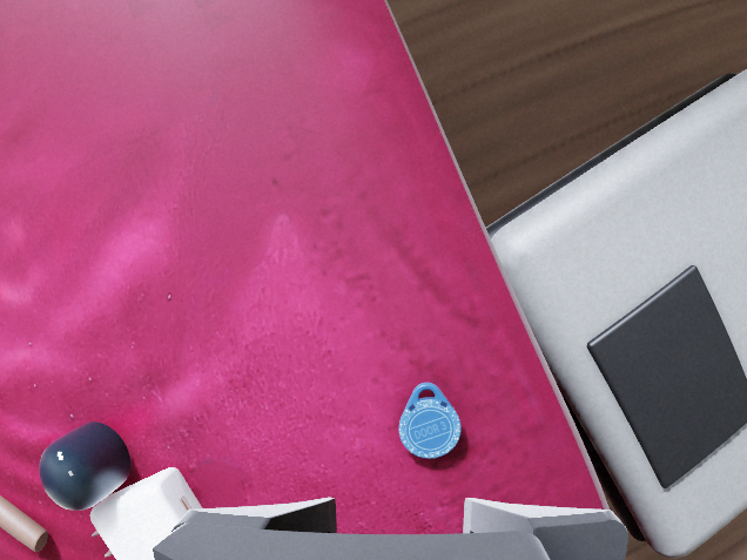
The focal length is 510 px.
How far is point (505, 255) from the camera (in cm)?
47.7
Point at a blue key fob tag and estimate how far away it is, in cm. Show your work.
Location: (424, 423)
Edge pixels: (416, 455), (445, 396)
Size in the image = sqrt((445 - 416)^2 + (455 - 396)^2) = 66 px
Actual size ≈ 2.9 cm
Distance from the camera = focal length * actual size / size in the image = 510 * 2.9 / 66 = 22.4 cm
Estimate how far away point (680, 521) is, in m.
0.497
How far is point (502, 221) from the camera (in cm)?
55.8
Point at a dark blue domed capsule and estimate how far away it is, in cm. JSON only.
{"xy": [81, 478], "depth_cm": 18.5}
